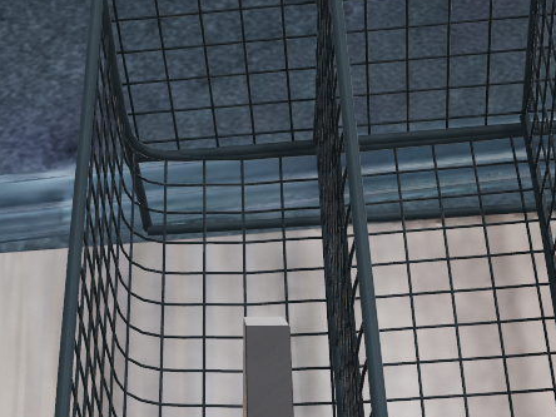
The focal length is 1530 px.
Question: Next, the distance between the surface at 323,87 and the wire mesh basket seen at 339,324.
Answer: roughly 8.2 centimetres

Question: Need depth of the wire mesh basket seen at 339,324 from the camera.
Answer: roughly 40.3 centimetres

Question: Not the pixel distance, the real one: how far is the surface at 347,353 from the surface at 337,352?
Answer: roughly 7.4 centimetres

Question: What's the camera's distance to the surface at 362,299?
Answer: roughly 32.8 centimetres

Question: what's the gap in depth from the surface at 347,353 to the surface at 514,130
Answer: roughly 14.2 centimetres

Question: Is the surface at 337,352 more distant from the camera than 30 centimetres?
Answer: yes

Question: Range to the surface at 249,388?
Answer: roughly 22.9 centimetres

Question: Measure how far the surface at 514,130 and the surface at 249,388 are from each other.
Answer: roughly 29.7 centimetres

